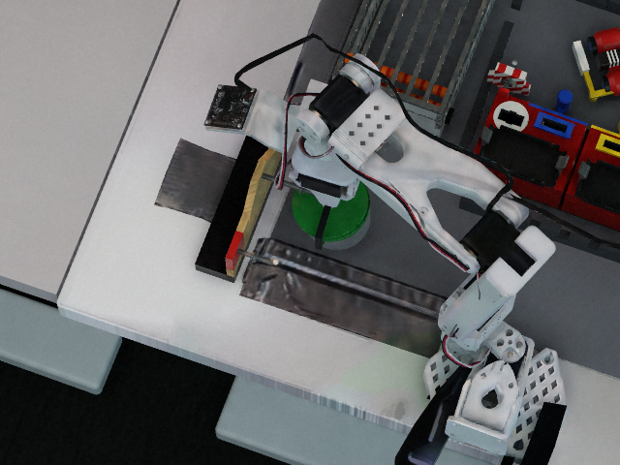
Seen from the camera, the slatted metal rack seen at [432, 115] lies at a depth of 6 feet.
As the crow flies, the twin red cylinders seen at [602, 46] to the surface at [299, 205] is 1 foot.
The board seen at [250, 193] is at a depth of 6 feet.
